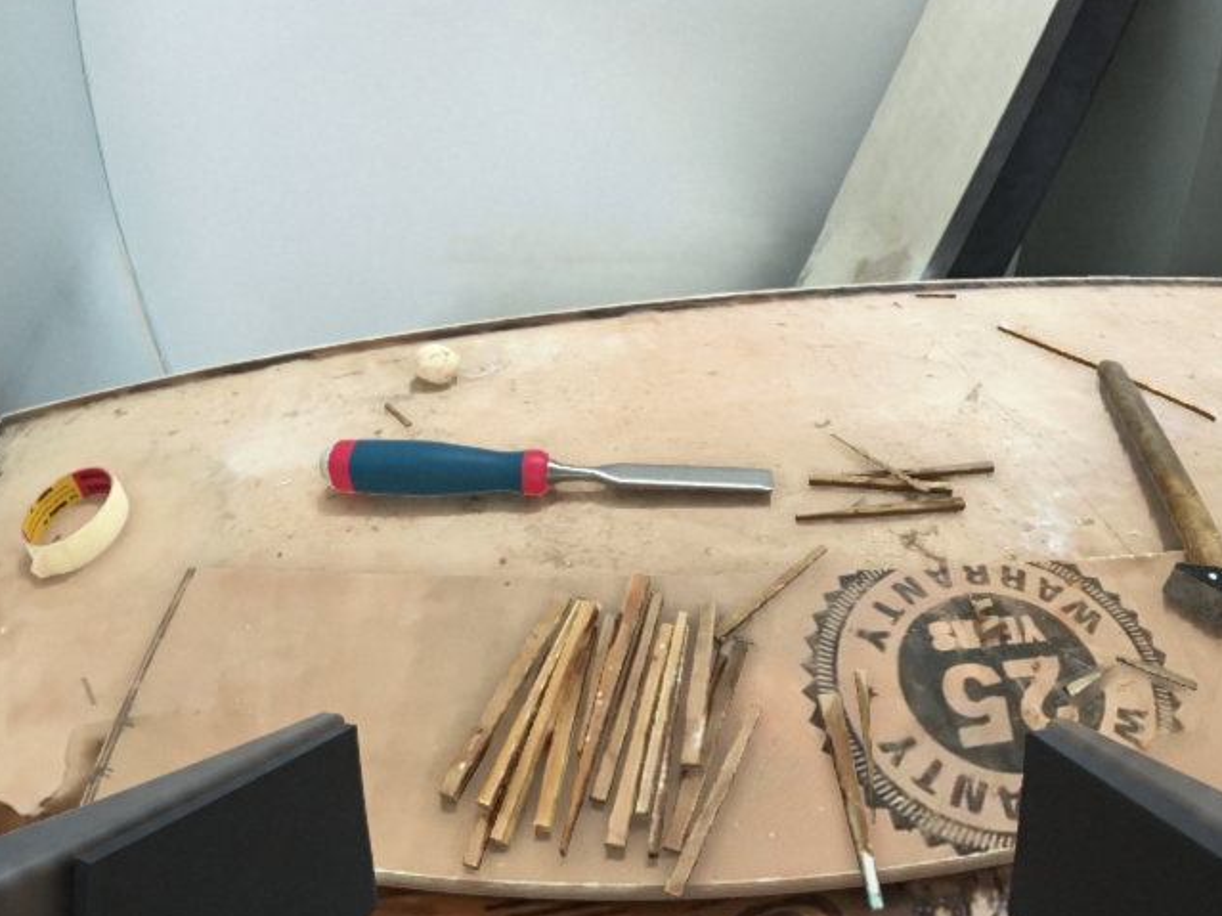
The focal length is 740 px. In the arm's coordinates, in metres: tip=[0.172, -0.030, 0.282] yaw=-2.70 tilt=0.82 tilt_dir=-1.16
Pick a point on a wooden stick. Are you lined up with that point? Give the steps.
Wooden stick: pixel (674, 878)
Going straight down, the gripper lands: below the image
Offset right in the image ≈ -0.007 m
Offset up in the image ≈ 0.054 m
Image right, in the arm's axes = (cos(yaw), sin(yaw)) = (cos(-2.70), sin(-2.70)) = (-0.904, -0.427)
Image up, in the arm's axes = (-sin(yaw), cos(yaw)) = (0.427, -0.904)
Move = offset right · image right + offset up · image up = -0.007 · (-0.904, -0.427) + 0.054 · (0.427, -0.904) = (0.029, -0.046) m
Target = tip + move = (0.172, -0.030) + (0.029, -0.046) = (0.201, -0.076) m
Distance to move = √(0.029² + (-0.046)²) = 0.054 m
Lined up (within 0.02 m)? 0.054 ≥ 0.02, so no
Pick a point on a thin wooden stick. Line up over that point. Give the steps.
Thin wooden stick: pixel (630, 610)
Going straight down, the gripper lands: below the image
Offset right in the image ≈ -0.032 m
Offset up in the image ≈ 0.181 m
Image right, in the arm's axes = (cos(yaw), sin(yaw)) = (cos(-2.70), sin(-2.70)) = (-0.904, -0.427)
Image up, in the arm's axes = (-sin(yaw), cos(yaw)) = (0.427, -0.904)
Move = offset right · image right + offset up · image up = -0.032 · (-0.904, -0.427) + 0.181 · (0.427, -0.904) = (0.106, -0.150) m
Target = tip + move = (0.172, -0.030) + (0.106, -0.150) = (0.278, -0.180) m
Distance to move = √(0.106² + (-0.150)²) = 0.184 m
Lined up to begin with (within 0.02 m)? 0.184 ≥ 0.02, so no
